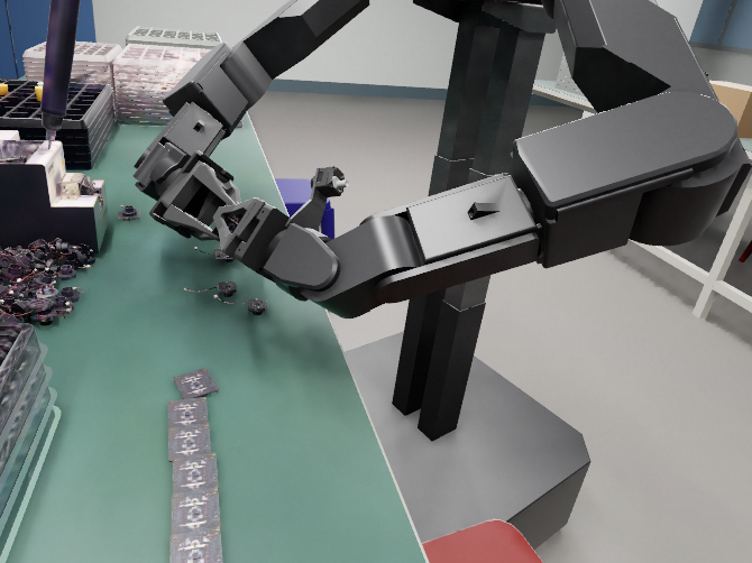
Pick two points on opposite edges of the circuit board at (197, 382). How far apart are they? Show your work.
Physical span ≈ 3.8 cm
Edge pixels: (178, 389), (213, 378)
Span in pixels = √((213 − 178)² + (389 − 378)²) = 37 px
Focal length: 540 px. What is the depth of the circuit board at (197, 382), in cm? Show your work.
Distance from the camera = focal length × physical span / span in pixels = 540 × 3.8 / 37 = 55.5 cm
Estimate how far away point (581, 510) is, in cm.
139.1
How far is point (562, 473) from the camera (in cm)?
117.8
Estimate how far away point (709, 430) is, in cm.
172.0
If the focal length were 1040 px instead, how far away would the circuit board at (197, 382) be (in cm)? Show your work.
Distance from the camera = focal length × physical span / span in pixels = 1040 × 3.8 / 37 = 106.8 cm
